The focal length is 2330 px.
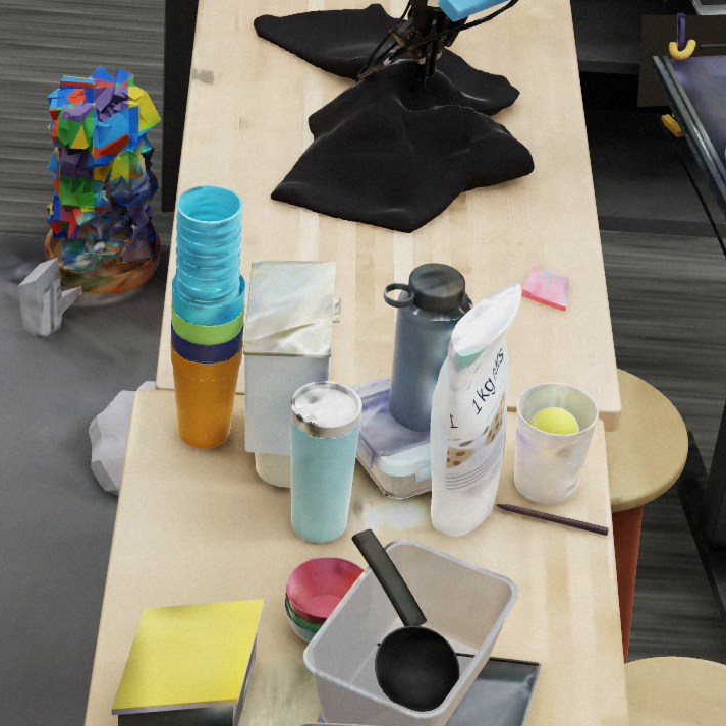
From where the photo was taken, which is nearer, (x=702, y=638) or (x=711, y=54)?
(x=702, y=638)

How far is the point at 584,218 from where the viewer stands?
10.903 ft

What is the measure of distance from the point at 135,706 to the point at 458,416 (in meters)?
0.506

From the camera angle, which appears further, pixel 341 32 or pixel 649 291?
pixel 649 291

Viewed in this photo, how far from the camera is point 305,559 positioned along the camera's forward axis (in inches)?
108.69

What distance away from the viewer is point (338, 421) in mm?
2674

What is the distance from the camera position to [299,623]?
2.621 meters

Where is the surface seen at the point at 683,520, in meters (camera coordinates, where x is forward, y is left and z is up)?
(4.353, -0.596, -0.293)

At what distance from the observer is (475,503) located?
278.0 centimetres

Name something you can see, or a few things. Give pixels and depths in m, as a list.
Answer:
- tall orange cup [201,384]: 2.818 m
- white food bag [479,385]: 2.691 m
- bright blue cylinder [198,211]: 2.743 m
- black cloth [449,141]: 3.364 m
- black ladle [424,658]: 2.570 m
- dark grey dustpan [498,696]: 2.609 m

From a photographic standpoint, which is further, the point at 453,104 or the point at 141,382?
the point at 141,382

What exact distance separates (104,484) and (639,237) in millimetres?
1406

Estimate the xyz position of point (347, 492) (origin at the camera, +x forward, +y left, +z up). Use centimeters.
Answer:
(274.6, 1.8, -15.2)

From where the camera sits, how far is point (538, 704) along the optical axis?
8.564 ft

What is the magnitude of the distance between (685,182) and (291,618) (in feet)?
8.995

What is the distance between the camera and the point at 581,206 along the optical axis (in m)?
3.346

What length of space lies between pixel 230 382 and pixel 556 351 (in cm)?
48.9

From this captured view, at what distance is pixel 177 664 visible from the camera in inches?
98.27
